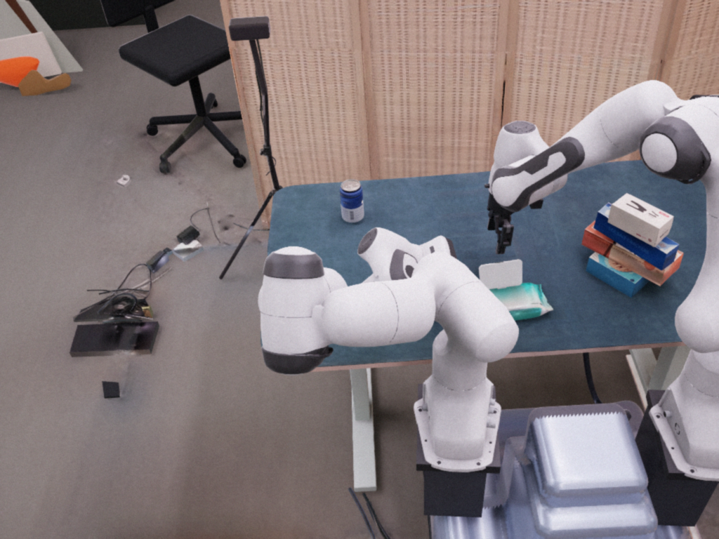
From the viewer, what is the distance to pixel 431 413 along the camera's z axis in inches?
59.82

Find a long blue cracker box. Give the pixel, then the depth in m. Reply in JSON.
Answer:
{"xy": [657, 258], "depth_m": 1.753}

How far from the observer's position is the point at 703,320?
1.270 m

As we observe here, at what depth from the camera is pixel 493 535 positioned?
1789 mm

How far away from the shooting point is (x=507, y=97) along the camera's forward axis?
260.7 centimetres

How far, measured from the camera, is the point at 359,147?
2861 mm

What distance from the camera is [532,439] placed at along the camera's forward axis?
1566 mm

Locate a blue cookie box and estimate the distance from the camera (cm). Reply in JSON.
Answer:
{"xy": [615, 271], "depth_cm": 183.7}

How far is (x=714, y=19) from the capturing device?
2.314 meters

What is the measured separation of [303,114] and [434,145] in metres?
0.509

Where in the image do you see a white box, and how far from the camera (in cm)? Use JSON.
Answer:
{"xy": [656, 223], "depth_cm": 171.8}

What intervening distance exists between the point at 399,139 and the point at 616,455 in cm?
161.8

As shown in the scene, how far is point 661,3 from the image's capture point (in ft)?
7.344

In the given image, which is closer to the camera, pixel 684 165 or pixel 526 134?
pixel 684 165

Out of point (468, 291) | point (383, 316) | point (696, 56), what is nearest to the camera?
point (383, 316)

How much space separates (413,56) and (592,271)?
1.076 meters

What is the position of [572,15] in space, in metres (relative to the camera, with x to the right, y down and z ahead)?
(0.676, -0.805, 2.345)

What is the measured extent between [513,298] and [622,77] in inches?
41.79

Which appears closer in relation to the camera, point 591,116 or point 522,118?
point 591,116

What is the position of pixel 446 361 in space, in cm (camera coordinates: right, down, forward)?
(16.8, 17.6, 141.9)
